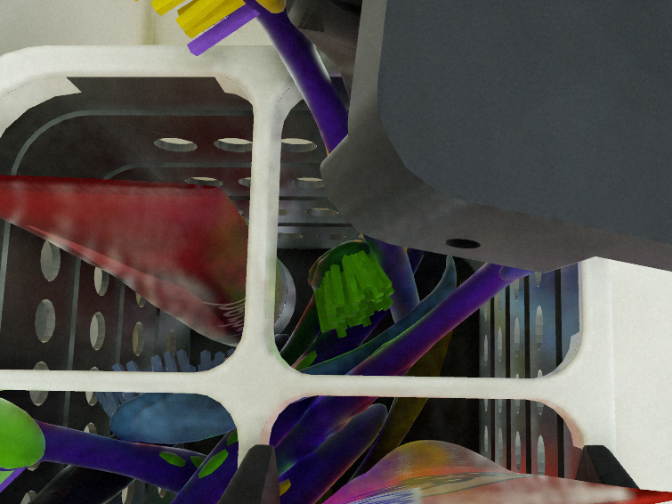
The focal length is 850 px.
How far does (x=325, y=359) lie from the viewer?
0.715 feet

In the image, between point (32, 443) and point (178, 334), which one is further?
point (178, 334)

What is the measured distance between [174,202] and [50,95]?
0.04m

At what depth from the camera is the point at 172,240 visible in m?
0.16

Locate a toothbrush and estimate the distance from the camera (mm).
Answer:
(369, 289), 184 mm

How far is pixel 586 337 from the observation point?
0.13 metres

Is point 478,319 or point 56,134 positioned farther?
point 478,319

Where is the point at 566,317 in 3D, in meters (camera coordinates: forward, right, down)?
(0.149, 0.041, 0.012)

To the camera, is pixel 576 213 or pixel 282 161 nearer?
pixel 576 213

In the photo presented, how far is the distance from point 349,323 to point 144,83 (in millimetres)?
81

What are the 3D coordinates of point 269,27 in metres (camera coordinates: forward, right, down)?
(0.123, -0.010, -0.032)

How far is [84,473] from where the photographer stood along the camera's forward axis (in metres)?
0.18

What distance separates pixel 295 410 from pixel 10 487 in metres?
0.06

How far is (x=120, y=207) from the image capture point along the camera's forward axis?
0.14 metres

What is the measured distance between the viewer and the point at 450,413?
259 mm

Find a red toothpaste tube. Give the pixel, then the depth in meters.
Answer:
[151, 232], 0.154 meters

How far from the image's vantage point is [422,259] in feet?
0.88

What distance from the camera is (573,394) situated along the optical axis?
13.2 centimetres

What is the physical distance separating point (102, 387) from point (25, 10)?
10.5cm
